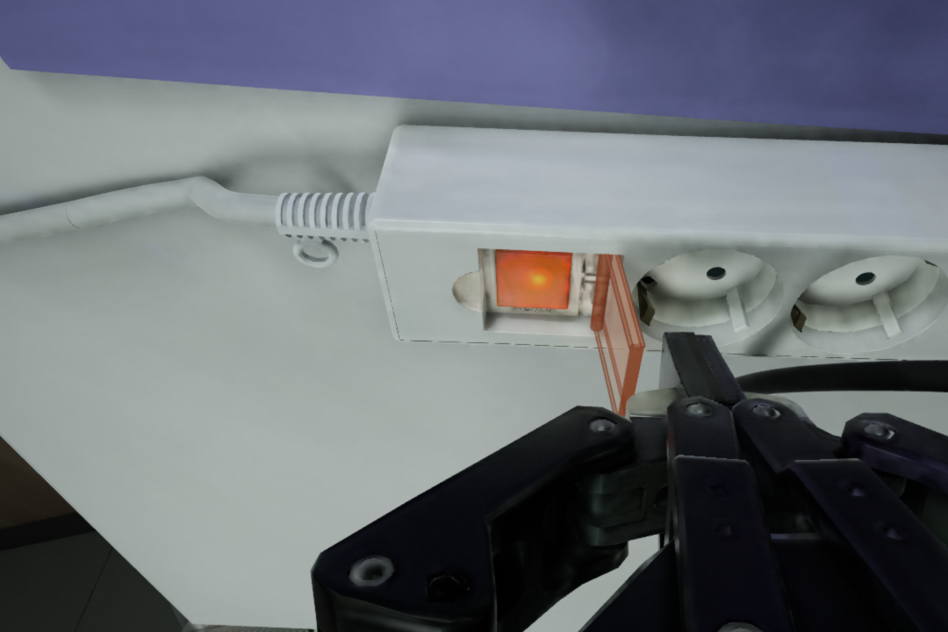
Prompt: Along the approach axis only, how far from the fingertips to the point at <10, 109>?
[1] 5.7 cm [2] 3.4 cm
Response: [2] 3.4 cm

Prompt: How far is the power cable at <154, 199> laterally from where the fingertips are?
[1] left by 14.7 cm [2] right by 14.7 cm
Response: [1] left by 14.7 cm

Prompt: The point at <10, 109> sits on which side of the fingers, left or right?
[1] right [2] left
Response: [2] left

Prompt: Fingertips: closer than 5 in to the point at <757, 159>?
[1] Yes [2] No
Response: [1] Yes

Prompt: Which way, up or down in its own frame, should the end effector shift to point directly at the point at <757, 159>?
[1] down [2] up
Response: [2] up

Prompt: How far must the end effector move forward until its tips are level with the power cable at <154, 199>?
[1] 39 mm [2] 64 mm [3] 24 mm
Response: [1] 39 mm

